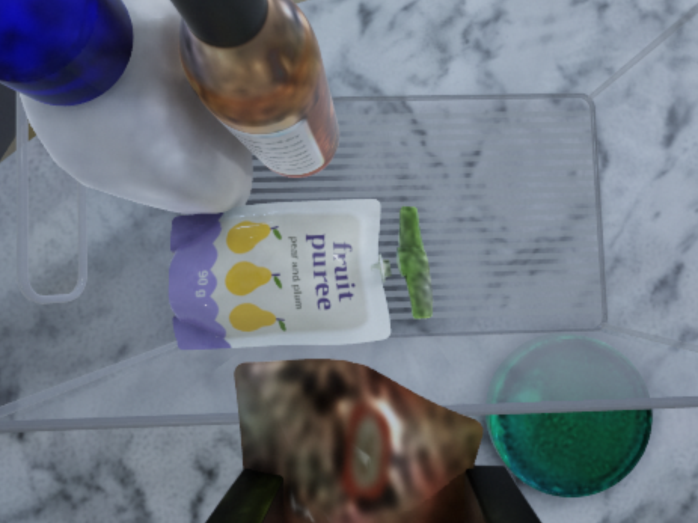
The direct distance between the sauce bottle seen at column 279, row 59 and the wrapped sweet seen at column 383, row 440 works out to 12 cm.
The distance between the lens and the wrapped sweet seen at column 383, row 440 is 6 cm.
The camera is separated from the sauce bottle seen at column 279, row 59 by 13 cm.
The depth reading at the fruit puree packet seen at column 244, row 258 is 21 cm.
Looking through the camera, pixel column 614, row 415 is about 22 cm away.
